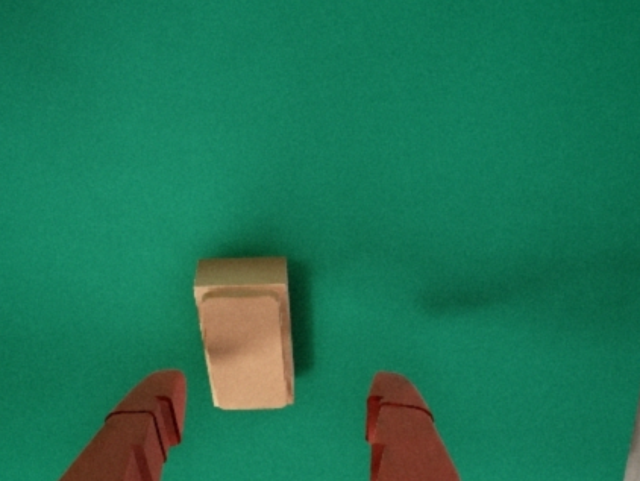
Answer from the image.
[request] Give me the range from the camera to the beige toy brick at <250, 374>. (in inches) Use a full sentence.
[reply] Relative to the camera, the beige toy brick at <250, 374> sits at a depth of 5.6 in.
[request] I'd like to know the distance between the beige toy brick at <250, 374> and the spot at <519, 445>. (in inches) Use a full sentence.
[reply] The vector from the beige toy brick at <250, 374> to the spot at <519, 445> has a length of 2.7 in.
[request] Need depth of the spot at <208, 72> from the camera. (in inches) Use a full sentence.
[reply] The camera sees the spot at <208, 72> at a depth of 4.5 in.
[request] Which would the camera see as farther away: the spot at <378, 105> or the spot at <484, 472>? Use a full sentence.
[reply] Comparing the spot at <378, 105> with the spot at <484, 472>, the object at greater depth is the spot at <484, 472>.
